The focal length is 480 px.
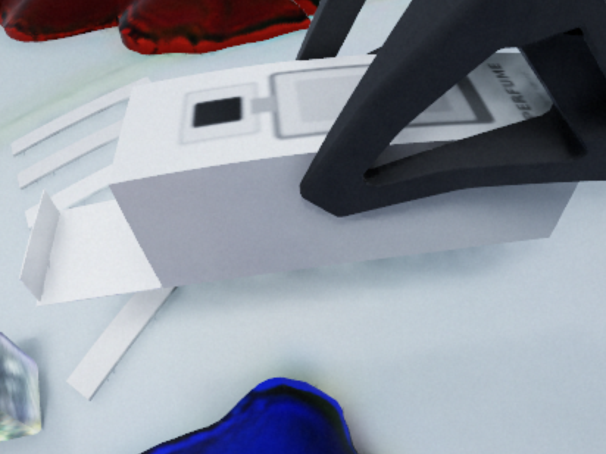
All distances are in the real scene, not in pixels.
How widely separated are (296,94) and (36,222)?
9.6cm

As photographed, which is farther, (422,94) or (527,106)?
(527,106)

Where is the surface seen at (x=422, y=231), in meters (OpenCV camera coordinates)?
(0.034, 0.001, 0.133)

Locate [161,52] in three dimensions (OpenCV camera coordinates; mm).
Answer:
(-115, -142, 357)

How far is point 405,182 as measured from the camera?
0.350ft

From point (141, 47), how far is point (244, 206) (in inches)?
11.86

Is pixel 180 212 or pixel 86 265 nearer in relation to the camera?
pixel 180 212

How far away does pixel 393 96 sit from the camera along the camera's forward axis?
0.274 ft

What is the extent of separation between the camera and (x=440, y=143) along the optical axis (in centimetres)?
10.7

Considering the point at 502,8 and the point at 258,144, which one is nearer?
the point at 502,8

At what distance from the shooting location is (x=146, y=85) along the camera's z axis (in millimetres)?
130

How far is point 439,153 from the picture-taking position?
0.347 ft

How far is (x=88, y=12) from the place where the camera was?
384 mm

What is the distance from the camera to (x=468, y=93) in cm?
11.9

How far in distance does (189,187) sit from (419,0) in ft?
0.21

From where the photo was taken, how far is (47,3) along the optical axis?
377 mm
